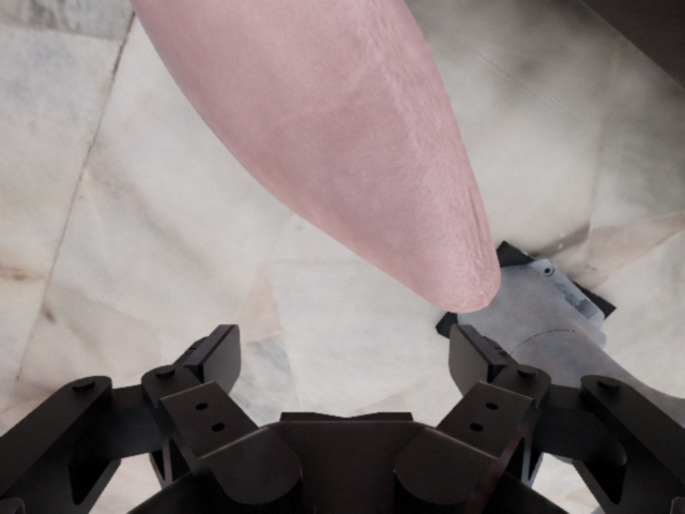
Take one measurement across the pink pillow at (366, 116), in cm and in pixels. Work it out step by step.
Real span ≈ 13.3 cm
Opposite edges: (257, 182), (439, 73)
Span in the image = √((439 - 257)² + (182 - 73)²) = 212 px
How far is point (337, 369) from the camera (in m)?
0.610
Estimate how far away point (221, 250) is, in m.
0.526
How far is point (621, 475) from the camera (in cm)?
8.8
